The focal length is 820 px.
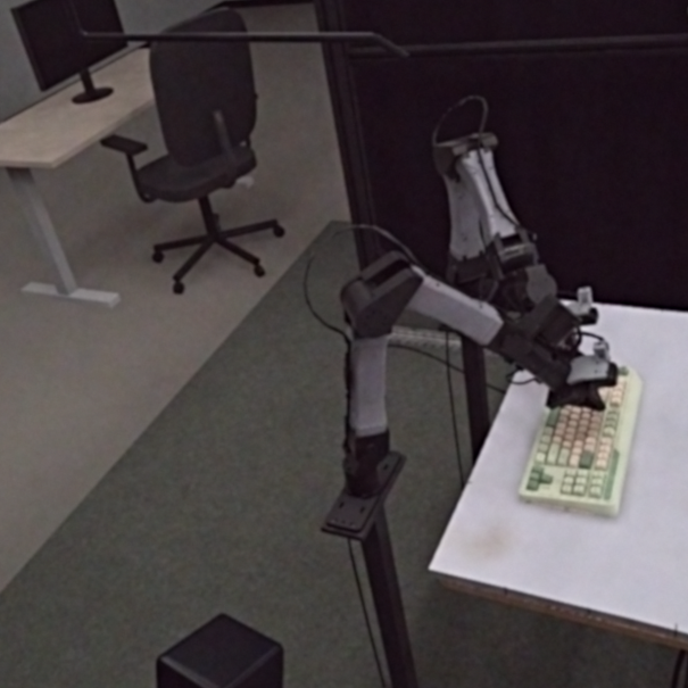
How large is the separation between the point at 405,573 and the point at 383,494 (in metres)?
0.805

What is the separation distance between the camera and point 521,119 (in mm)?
2607

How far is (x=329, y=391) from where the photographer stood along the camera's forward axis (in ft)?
9.478

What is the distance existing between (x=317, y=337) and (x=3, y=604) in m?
1.441

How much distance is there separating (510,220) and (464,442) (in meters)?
1.131

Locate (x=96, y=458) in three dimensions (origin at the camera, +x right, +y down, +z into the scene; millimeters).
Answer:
(-848, 393, 2797)

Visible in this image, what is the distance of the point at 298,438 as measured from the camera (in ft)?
8.896

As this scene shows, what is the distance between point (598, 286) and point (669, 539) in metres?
1.698

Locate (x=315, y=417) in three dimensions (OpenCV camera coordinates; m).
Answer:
(-0.096, 0.250, 2.784)

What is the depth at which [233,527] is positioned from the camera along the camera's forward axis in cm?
243.1

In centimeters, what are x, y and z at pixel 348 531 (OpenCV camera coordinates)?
(0.8, 32.1, 141.3)

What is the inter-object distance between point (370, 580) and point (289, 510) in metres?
0.866

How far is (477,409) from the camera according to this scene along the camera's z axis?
2.084m

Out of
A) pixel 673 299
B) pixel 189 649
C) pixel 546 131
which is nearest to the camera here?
pixel 189 649

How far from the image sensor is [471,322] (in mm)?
1326

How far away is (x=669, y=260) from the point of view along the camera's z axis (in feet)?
8.930

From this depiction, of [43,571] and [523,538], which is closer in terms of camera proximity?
[523,538]

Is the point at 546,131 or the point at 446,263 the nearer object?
the point at 546,131

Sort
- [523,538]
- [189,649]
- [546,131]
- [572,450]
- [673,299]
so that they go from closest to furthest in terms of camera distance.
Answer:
[189,649]
[523,538]
[572,450]
[546,131]
[673,299]

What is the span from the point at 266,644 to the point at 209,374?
2.552 m

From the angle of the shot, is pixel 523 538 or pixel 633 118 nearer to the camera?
pixel 523 538

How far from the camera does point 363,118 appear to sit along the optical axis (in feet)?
9.328

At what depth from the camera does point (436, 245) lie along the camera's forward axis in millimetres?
3051
